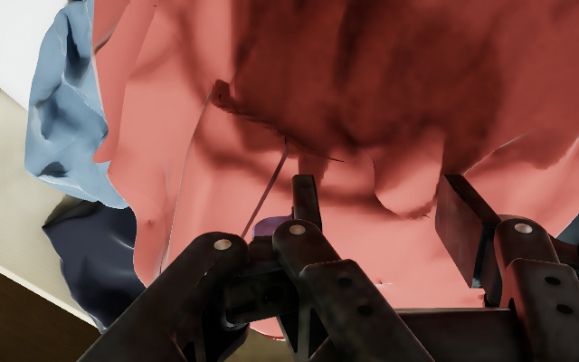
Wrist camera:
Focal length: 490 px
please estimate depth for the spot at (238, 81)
18.3 centimeters

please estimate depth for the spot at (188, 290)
9.9 centimeters

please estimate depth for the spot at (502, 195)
18.2 centimeters

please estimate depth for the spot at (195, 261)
10.9 centimeters

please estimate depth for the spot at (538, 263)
10.0 centimeters

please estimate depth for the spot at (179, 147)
21.3 centimeters

